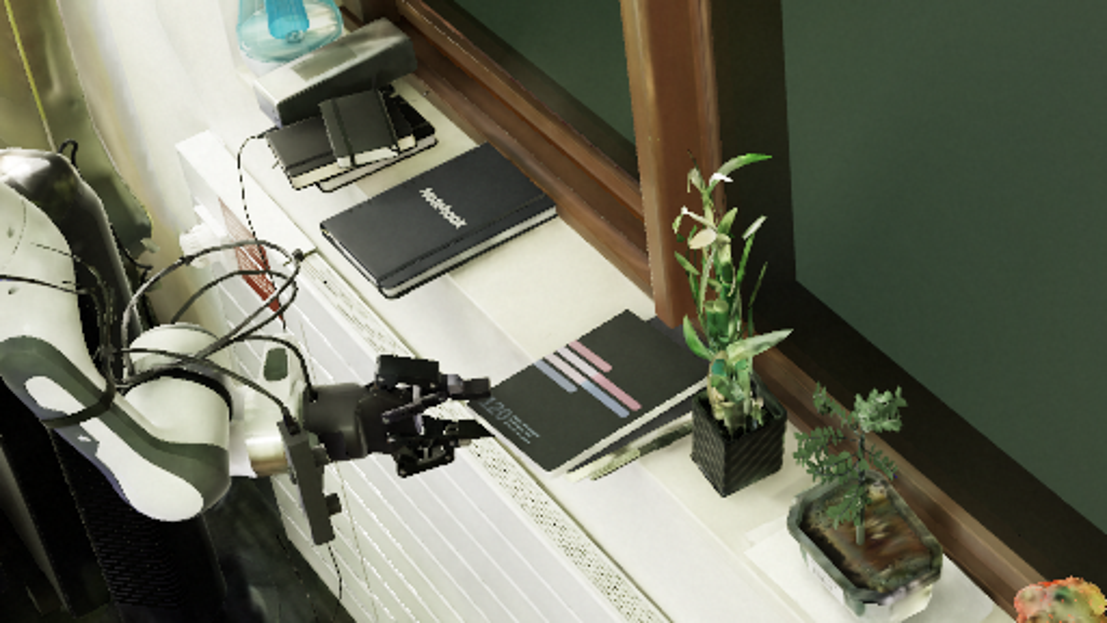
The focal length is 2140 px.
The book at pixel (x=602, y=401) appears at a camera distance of 2.0m.
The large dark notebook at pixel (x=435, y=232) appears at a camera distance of 2.2m.
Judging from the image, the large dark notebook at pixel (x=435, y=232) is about 0.2m long.
